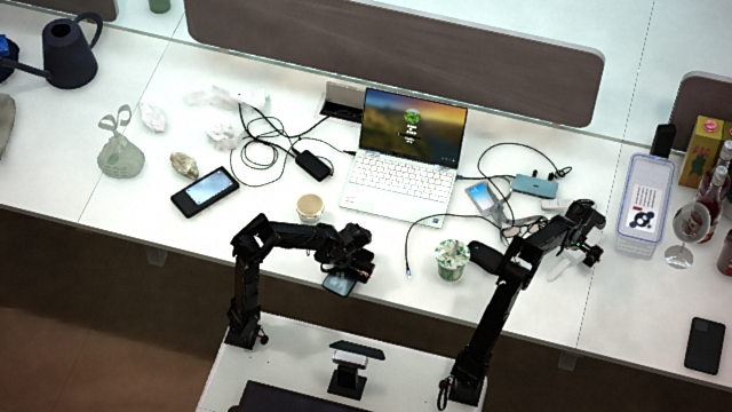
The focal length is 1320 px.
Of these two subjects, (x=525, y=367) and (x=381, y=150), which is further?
(x=525, y=367)

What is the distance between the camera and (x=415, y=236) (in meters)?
3.687

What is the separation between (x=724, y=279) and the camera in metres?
3.612

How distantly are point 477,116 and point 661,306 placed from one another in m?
0.806

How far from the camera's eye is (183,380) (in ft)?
13.940

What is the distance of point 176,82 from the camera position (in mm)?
4008

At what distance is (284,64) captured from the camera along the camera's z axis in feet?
13.330

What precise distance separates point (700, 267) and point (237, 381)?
4.278 feet

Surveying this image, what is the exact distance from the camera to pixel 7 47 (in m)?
3.977

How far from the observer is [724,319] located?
11.609 ft

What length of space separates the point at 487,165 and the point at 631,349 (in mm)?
701

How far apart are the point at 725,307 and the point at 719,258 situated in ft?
0.444

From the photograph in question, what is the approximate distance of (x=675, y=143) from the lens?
381.6 centimetres

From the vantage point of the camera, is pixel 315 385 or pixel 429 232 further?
pixel 429 232

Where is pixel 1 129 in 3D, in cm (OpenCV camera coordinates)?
(-106.1, -22.2, 384.9)

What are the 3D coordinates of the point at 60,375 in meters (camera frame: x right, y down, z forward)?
(-0.986, 0.547, 4.255)

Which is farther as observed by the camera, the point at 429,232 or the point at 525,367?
the point at 525,367
